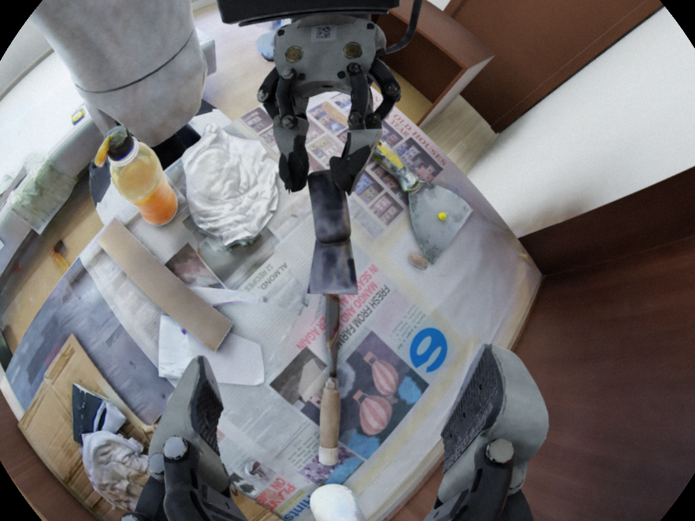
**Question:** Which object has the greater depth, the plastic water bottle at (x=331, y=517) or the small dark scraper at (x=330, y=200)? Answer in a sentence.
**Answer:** In this photo, of the plastic water bottle at (x=331, y=517) and the small dark scraper at (x=330, y=200), the more distant one is the plastic water bottle.

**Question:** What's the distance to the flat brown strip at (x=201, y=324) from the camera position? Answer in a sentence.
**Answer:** The camera sees the flat brown strip at (x=201, y=324) at a depth of 30.2 cm.

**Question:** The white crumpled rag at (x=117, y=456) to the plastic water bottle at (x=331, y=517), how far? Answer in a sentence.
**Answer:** The plastic water bottle at (x=331, y=517) lies at a distance from the white crumpled rag at (x=117, y=456) of about 27.7 cm.

